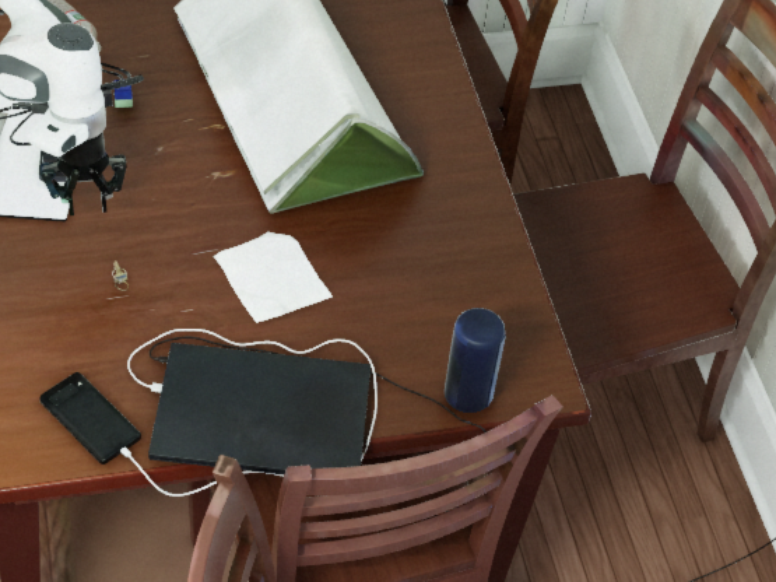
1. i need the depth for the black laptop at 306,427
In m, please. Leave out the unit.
2.70
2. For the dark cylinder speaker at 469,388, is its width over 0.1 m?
no
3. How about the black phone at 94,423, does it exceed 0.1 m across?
no
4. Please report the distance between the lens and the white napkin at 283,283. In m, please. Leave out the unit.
2.92
